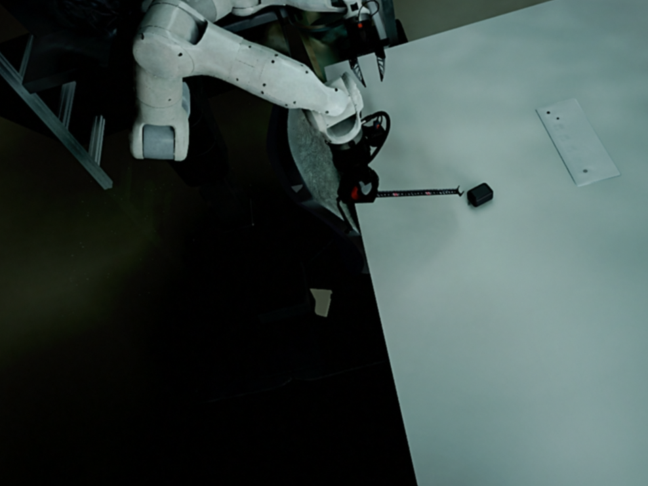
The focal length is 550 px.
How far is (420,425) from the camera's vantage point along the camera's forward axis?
120.1cm

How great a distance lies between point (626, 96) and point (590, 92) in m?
0.092

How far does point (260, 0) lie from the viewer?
1609 mm

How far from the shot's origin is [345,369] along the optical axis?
2035 millimetres

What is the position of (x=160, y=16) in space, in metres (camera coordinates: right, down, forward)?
(-0.275, -0.381, 0.928)

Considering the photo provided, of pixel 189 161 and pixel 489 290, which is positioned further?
pixel 189 161

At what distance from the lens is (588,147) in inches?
58.51

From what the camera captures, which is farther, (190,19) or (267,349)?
(267,349)

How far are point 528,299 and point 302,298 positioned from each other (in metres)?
1.019

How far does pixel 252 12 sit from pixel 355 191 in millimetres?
725

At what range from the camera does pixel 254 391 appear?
2068 millimetres

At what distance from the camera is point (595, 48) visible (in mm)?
1672

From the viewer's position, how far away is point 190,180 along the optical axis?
1.528 m

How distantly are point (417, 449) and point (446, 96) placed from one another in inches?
41.62

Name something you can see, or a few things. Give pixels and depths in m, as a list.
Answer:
- tape measure (348, 185): 1.200 m

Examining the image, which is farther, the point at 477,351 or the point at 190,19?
the point at 477,351

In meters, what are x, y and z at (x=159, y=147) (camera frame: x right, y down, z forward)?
(-0.351, -0.203, 1.181)

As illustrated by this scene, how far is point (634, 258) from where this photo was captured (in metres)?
1.292
